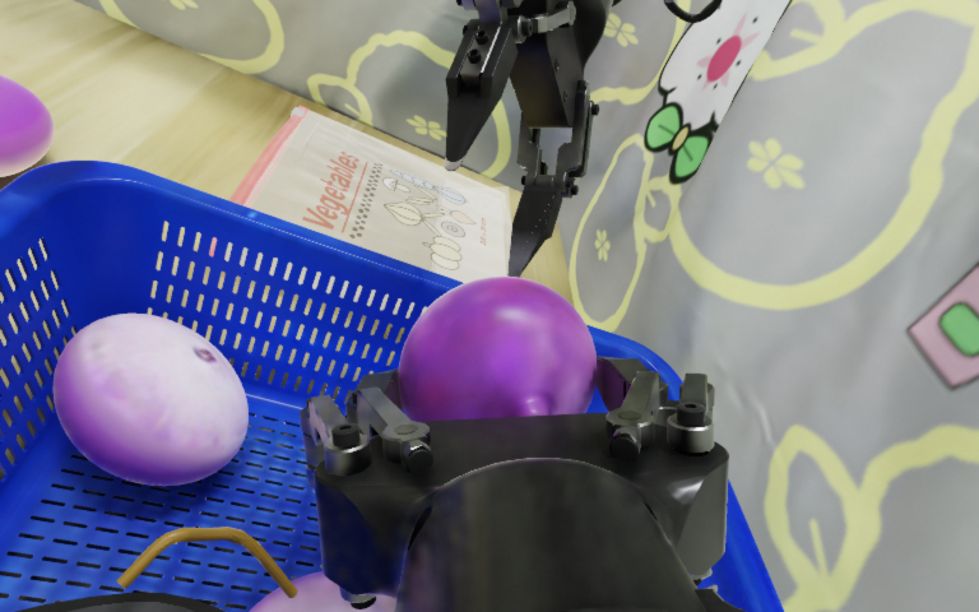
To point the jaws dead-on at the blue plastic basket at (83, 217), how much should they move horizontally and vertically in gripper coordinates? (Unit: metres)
left: 0.184 m; up: 0.063 m

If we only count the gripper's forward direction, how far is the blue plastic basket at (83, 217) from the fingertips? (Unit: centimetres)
2.2 cm

